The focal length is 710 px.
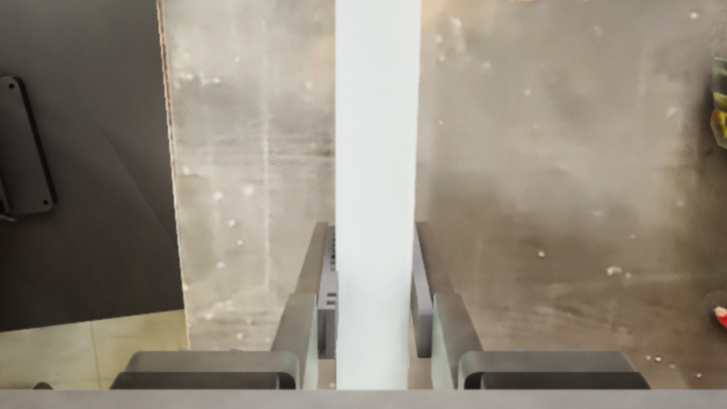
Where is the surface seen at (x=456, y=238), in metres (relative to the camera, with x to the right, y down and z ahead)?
(0.044, 0.016, 0.336)

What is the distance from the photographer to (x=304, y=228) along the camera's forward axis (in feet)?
1.100

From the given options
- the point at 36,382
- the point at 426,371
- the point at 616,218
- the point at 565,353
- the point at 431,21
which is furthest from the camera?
the point at 36,382

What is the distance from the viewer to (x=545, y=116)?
31.8 centimetres

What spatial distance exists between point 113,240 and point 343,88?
84.3 centimetres

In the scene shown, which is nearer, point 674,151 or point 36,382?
point 674,151

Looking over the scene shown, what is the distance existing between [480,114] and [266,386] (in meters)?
0.237

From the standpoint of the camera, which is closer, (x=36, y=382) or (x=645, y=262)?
(x=645, y=262)

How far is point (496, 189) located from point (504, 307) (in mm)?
60

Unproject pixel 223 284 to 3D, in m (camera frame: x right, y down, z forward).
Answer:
(-0.068, 0.039, 0.344)

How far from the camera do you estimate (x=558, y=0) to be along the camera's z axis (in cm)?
30.3

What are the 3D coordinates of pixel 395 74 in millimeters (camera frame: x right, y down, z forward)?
(7, -28, 156)

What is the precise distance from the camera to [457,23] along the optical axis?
306mm

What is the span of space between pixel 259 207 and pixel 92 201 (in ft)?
2.154

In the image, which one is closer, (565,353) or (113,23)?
(565,353)

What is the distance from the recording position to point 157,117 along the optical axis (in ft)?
2.894

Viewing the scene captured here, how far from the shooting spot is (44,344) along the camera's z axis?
135.7 centimetres

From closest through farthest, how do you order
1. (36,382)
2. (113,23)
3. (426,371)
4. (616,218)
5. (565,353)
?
(565,353) < (616,218) < (426,371) < (113,23) < (36,382)

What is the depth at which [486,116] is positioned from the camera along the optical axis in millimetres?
318

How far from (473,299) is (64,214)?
2.384ft

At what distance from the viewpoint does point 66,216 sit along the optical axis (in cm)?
92.3

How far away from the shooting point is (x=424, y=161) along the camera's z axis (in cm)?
32.5

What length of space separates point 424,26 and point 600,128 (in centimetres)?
9.1
